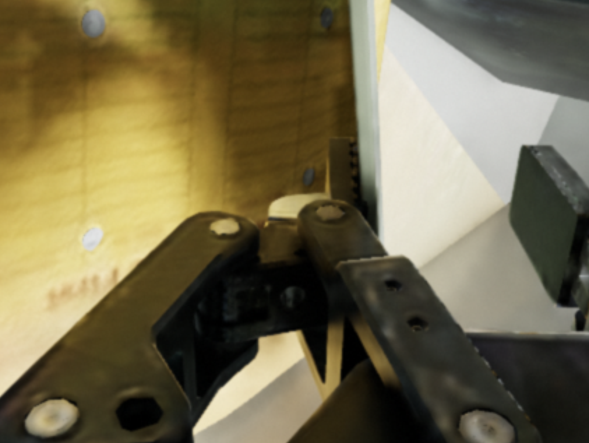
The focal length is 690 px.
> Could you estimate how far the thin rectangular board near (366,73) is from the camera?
11.5 centimetres
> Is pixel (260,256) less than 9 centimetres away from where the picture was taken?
nope
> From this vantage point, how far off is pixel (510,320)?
43.1 centimetres
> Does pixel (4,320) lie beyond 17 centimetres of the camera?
yep
